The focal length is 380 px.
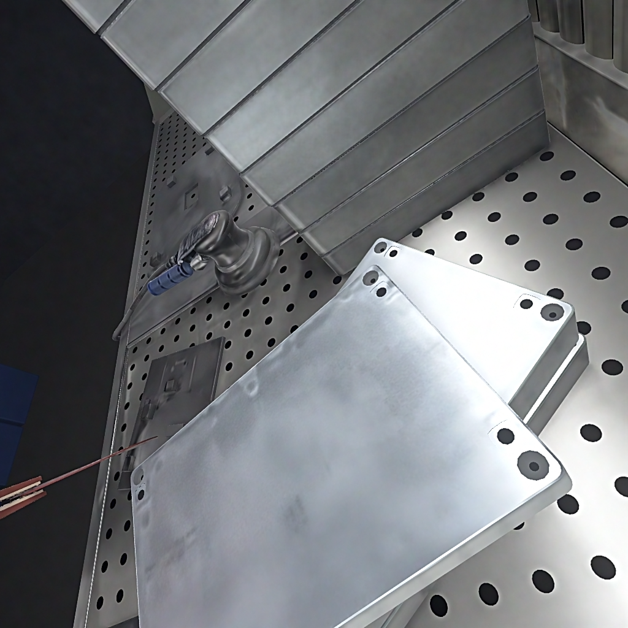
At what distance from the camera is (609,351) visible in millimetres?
275

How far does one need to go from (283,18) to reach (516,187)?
26.4 centimetres

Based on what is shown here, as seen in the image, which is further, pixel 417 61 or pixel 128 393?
pixel 128 393

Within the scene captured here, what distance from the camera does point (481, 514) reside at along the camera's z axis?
0.533 feet

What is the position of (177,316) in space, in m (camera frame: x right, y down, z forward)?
(-0.222, 0.004, 0.625)

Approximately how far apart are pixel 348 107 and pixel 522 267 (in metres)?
0.20

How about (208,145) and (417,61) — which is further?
(208,145)

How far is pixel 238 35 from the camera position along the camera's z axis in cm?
25.9

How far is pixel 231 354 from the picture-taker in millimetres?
502

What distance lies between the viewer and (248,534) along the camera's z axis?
22.0 centimetres

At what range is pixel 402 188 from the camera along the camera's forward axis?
0.38m

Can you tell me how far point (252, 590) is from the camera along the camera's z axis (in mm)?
203

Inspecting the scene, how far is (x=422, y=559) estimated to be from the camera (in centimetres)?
16.7

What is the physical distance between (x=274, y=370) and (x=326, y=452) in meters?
0.07

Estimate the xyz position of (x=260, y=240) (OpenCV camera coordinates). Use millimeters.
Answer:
(-76, -103, 540)

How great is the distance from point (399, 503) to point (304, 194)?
274mm
